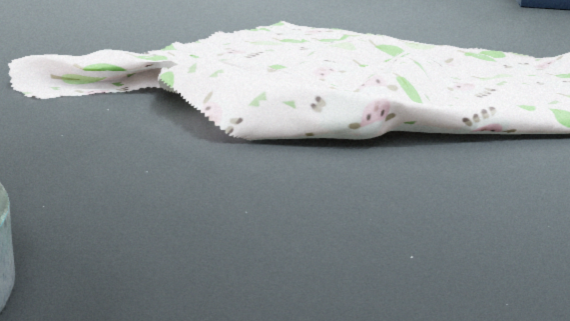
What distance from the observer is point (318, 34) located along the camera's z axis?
67.1 cm

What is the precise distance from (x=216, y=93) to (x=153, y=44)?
0.199 m

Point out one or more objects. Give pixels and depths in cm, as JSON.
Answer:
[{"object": "white cloth", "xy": [387, 90], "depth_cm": 45.6}]

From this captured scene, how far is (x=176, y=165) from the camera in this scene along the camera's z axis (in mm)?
391

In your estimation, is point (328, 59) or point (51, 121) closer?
point (51, 121)

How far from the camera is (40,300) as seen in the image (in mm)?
274

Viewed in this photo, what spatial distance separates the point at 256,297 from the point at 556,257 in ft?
0.306

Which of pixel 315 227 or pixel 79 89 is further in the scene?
pixel 79 89

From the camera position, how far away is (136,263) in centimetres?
30.0

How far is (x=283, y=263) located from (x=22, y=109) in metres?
0.197

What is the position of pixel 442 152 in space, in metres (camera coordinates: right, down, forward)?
(0.061, -0.003, 0.422)

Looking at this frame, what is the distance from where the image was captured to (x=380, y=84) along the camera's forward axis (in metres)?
0.457

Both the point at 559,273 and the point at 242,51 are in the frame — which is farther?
the point at 242,51

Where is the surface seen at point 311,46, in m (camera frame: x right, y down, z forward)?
(0.015, -0.065, 0.625)

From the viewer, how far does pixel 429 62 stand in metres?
0.557

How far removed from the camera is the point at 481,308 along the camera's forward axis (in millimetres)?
277

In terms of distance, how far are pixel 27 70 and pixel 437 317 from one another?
28.6 centimetres

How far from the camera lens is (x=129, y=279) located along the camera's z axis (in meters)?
0.289
